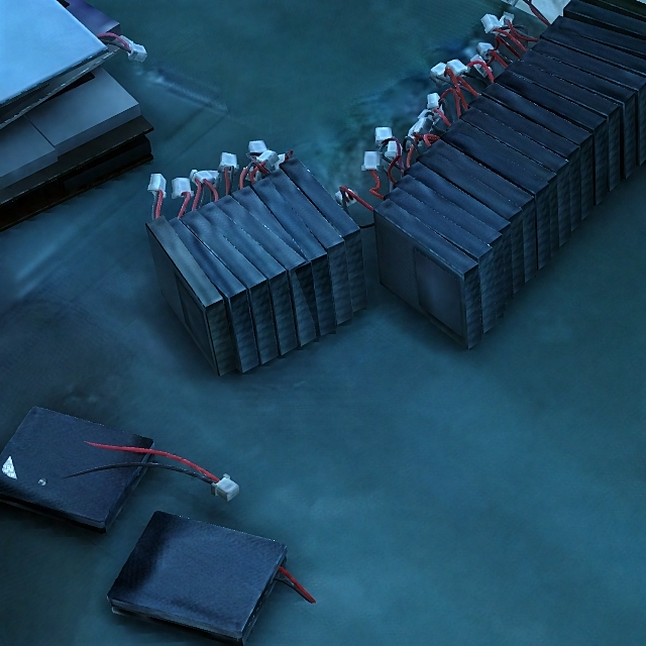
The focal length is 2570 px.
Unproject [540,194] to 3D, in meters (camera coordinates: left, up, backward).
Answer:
(-0.050, 0.030, -0.592)

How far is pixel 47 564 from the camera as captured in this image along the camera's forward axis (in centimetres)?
55.8

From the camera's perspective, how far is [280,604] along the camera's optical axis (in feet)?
1.788

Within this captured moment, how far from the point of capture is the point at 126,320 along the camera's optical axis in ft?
1.997

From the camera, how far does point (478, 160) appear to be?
60.0 centimetres

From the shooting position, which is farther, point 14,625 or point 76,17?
point 76,17

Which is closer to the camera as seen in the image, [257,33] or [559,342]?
[559,342]

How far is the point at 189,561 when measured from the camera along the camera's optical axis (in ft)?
1.796

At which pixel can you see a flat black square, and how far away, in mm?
(208, 576), 544 mm

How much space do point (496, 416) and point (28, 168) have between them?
0.450ft

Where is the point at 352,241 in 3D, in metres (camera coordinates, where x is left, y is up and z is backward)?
(-0.007, 0.019, -0.588)

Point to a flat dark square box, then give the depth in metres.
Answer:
(218, 636), 0.537 metres

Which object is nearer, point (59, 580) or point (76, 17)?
point (59, 580)

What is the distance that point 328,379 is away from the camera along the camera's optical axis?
59.0cm

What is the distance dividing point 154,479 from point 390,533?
56 mm

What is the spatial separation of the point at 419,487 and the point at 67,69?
137 millimetres

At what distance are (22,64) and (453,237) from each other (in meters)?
0.117

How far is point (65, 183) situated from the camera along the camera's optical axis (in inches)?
25.11

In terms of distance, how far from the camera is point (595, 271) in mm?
607
